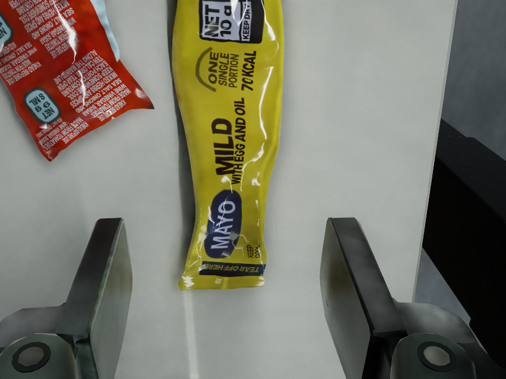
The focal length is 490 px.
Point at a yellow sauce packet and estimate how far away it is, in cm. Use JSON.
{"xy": [230, 63], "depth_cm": 13.2}
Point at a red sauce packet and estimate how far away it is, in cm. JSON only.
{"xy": [34, 61], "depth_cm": 12.9}
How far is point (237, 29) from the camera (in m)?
0.129
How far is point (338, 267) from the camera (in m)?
0.104
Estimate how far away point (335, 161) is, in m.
0.151
